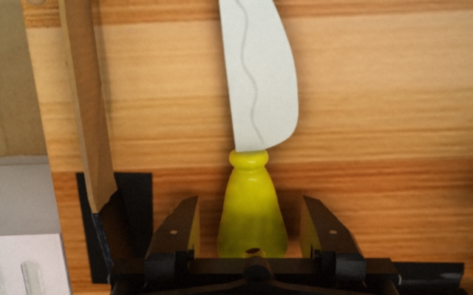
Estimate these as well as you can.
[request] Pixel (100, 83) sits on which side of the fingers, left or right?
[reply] It's left for pixel (100, 83).
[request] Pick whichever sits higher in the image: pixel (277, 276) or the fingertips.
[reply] The fingertips are higher in the image.
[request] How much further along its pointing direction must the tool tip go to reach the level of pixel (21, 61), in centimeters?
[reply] 10.8 cm from the fingertips.
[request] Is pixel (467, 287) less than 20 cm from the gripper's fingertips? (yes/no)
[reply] yes
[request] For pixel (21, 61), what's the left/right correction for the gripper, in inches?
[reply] Best guess: 5.7 in to the left.
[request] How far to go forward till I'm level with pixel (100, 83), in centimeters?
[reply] Approx. 0.6 cm.
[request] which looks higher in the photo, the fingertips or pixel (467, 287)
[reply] In the photo, the fingertips appear higher than pixel (467, 287).
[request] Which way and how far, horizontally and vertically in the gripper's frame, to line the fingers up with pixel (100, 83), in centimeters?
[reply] Go 6.3 cm to the left and 6.1 cm up.
